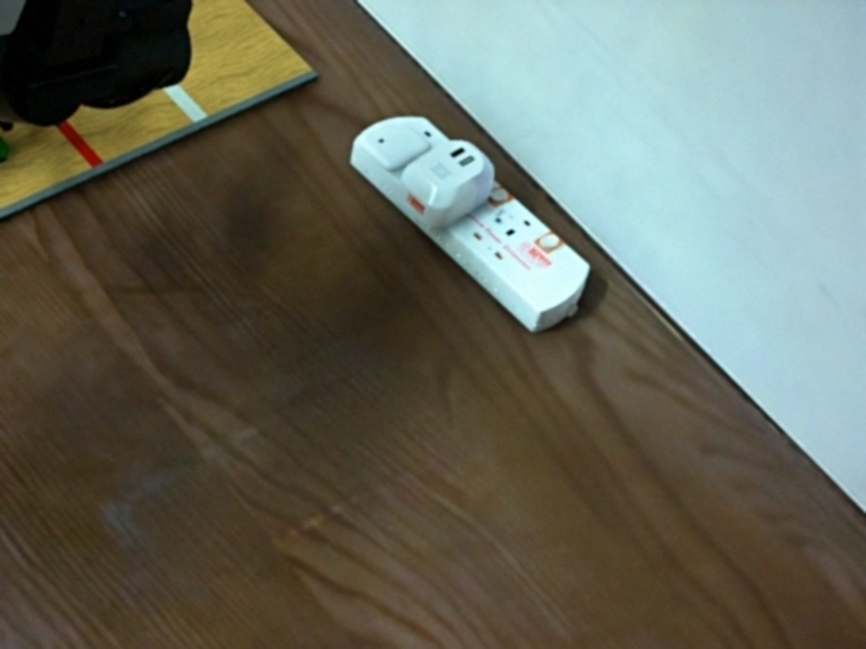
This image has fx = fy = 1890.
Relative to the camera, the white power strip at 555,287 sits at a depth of 1.33 m.
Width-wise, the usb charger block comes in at 0.07 m.
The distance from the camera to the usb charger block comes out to 1.33 m.
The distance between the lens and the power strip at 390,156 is 1.37 m.
